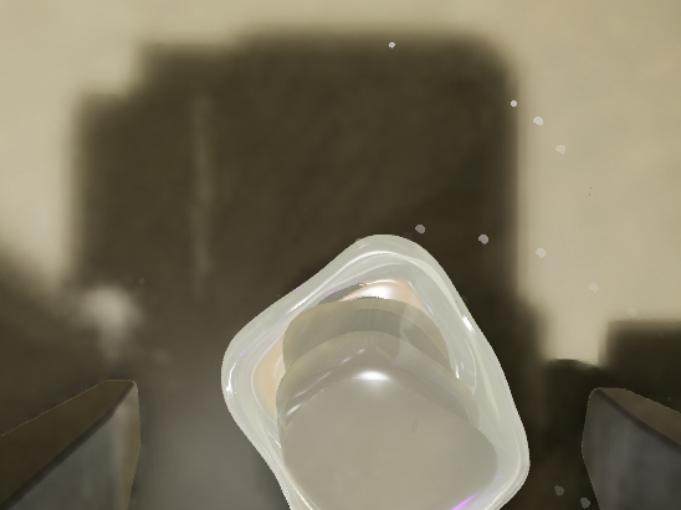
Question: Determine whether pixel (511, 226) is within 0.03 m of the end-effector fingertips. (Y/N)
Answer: N

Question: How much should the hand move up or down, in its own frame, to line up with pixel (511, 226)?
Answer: 0.020 m up

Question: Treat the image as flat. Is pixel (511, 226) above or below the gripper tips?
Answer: above

